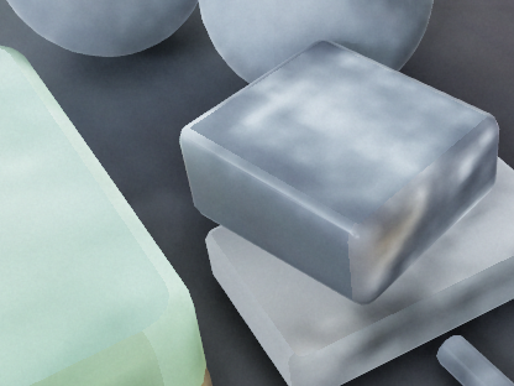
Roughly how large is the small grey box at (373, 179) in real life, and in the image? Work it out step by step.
True size ≈ 5.1 cm
Edges: (229, 96), (453, 226)
Size in pixels = √((453 − 229)² + (226 − 96)²) = 259 px
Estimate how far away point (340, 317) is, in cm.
17.3
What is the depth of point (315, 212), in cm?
16.5
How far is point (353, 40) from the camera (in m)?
0.21
